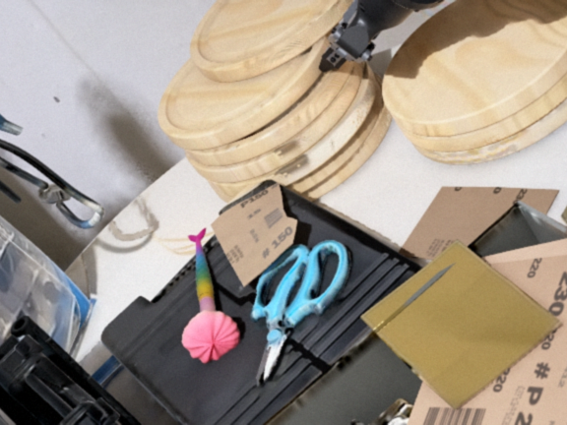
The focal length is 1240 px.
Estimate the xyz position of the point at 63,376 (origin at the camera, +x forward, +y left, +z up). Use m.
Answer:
(1.006, 0.180, -0.134)

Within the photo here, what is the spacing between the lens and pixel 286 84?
118.9cm

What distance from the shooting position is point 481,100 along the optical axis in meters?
1.10

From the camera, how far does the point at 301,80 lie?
3.905ft

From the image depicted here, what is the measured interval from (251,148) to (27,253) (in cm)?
26.1

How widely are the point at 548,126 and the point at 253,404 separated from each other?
370 millimetres

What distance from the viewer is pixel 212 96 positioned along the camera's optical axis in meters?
1.25

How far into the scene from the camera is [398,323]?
897 mm

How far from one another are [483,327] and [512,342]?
33 millimetres

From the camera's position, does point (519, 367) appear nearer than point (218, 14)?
Yes

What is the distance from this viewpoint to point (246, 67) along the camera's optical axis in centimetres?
122.5

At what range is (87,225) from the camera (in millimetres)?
1268

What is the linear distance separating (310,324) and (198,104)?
0.34 meters

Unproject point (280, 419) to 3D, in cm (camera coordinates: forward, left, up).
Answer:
(88.9, 0.2, -14.9)

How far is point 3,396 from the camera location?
3.632 feet

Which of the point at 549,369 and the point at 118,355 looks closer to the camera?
the point at 549,369

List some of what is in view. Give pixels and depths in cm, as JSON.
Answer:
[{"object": "gold sandpaper square", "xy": [471, 352], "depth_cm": 84.6}, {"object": "light blue scissors", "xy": [275, 309], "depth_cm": 102.9}]

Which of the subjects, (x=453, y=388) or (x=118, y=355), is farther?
(x=118, y=355)
